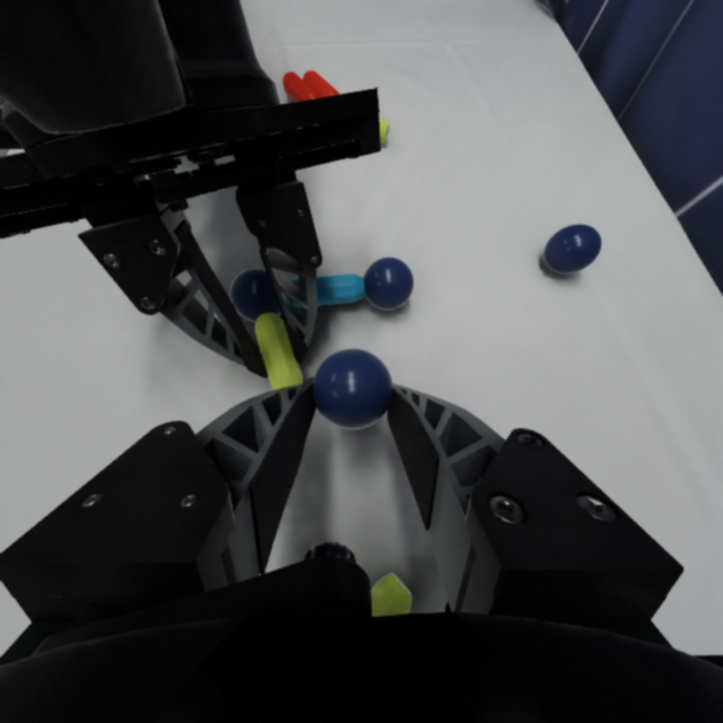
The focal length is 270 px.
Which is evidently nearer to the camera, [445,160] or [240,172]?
[240,172]

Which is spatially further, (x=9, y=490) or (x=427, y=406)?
(x=9, y=490)

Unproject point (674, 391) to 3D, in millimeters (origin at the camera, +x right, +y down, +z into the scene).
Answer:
(220, 21, 187)

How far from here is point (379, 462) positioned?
0.160 m

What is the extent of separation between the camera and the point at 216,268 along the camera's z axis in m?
0.200

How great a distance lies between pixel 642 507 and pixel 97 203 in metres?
0.302

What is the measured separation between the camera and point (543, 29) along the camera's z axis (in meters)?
0.357

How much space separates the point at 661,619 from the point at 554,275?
0.221 m

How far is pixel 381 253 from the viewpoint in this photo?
21.4cm

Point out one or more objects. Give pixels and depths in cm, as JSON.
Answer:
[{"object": "light blue stick", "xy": [340, 292], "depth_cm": 17.2}, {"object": "dark blue ball", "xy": [363, 394], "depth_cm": 9.9}]

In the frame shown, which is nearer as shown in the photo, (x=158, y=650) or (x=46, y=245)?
(x=158, y=650)

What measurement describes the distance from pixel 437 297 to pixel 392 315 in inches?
1.54

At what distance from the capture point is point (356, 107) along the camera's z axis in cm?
9.5

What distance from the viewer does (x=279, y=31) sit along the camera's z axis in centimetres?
31.9

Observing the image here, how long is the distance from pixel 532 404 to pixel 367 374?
0.452ft

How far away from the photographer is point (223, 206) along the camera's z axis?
0.222 m

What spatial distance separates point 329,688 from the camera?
0.016 metres

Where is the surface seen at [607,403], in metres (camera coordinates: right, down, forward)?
(0.167, 0.029, 0.181)
